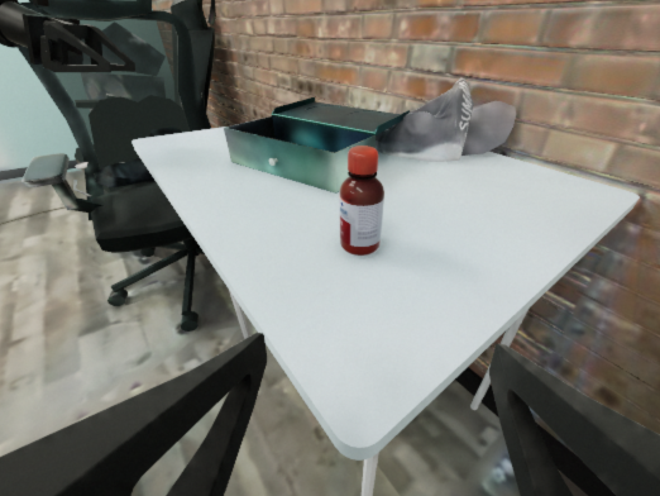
> Please report the distance between the lens and the small red bottle at (358, 229).
Roughly 30.7 cm from the viewpoint.
> ok so the grey baseball cap at (454, 117) and pixel (229, 414), which one is further away from the camera in this shot
The grey baseball cap at (454, 117) is further away.
> i need the depth for the dark green box at (312, 132)
Estimated at 58.0 cm.
> How far is the dark green box at (312, 132) away from the grey baseball cap at (454, 117)?
Close to 26.5 cm.
